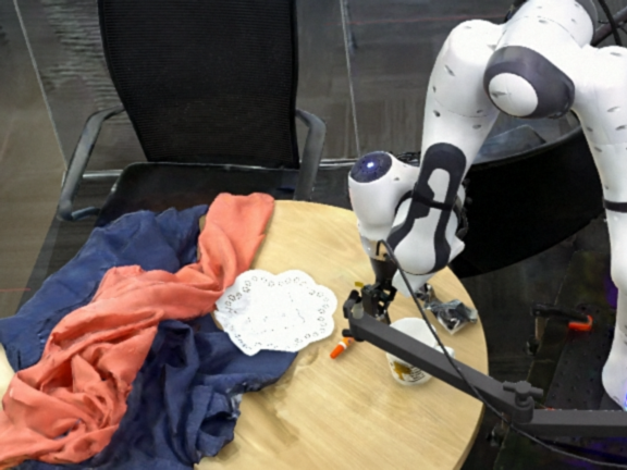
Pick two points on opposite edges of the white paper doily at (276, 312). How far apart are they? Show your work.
True size ≈ 21.7 cm
Opposite edges: (214, 312), (332, 312)
Apparent size = 332 − 214 = 118 px
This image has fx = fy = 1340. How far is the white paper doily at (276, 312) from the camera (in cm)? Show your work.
Distance = focal length × true size ÷ apparent size = 1340 × 21.7 ÷ 118 = 246.4 cm
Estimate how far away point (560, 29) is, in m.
1.757
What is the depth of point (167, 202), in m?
3.120
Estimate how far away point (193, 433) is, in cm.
226.7
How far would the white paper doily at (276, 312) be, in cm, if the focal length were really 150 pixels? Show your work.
Distance = focal length × true size ÷ apparent size = 150 × 21.7 ÷ 118 = 27.6 cm
